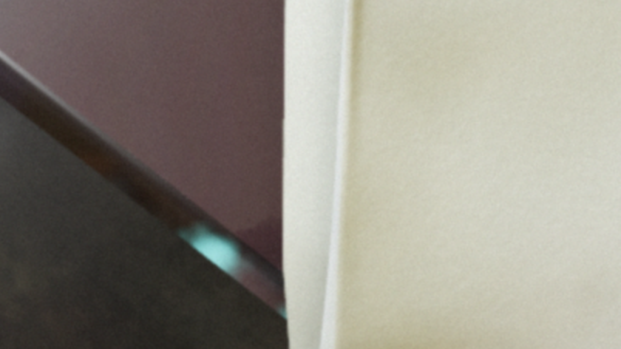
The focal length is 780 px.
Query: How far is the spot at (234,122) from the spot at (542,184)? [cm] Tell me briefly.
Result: Roughly 5.0 centimetres.
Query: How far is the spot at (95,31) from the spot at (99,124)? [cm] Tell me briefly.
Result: Roughly 1.5 centimetres.
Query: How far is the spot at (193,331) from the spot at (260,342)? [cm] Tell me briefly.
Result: Roughly 3.5 centimetres.
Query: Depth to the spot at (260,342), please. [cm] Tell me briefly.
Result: Roughly 40.4 centimetres.
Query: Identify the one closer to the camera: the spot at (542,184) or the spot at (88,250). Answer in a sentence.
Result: The spot at (542,184) is closer.
